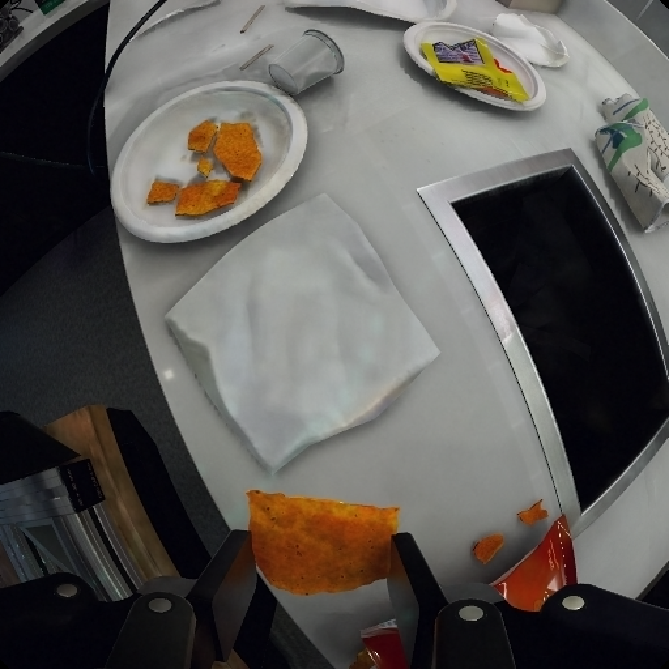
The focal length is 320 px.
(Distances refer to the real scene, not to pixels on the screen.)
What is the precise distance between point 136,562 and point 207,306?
24.5cm

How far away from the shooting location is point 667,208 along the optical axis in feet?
0.645

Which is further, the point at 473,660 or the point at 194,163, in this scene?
the point at 194,163

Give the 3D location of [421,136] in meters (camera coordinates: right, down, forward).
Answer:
(0.066, -0.150, 0.206)

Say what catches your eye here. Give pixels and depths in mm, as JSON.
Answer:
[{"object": "white napkin", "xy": [292, 288], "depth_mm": 182}, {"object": "white plate", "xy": [130, 187], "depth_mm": 186}, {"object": "yellow wrapper", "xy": [477, 69], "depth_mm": 198}, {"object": "clear plastic cup", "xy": [306, 58], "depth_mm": 176}, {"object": "orange chip", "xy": [352, 544], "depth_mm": 77}]

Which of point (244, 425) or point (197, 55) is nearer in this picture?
point (244, 425)

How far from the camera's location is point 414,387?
0.180 m

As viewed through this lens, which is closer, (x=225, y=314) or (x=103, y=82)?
(x=225, y=314)

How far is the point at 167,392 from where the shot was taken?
177mm

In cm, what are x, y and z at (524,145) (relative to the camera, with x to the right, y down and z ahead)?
(16.3, -16.2, 20.9)

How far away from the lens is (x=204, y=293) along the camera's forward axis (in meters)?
0.181

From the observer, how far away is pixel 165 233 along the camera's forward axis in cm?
17.5

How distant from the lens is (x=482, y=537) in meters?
0.166

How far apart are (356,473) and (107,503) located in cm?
22.6

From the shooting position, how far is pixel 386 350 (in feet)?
0.587

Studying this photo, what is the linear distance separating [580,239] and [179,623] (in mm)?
367

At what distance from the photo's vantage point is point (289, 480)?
6.75 inches

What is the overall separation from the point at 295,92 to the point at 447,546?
13.47 inches
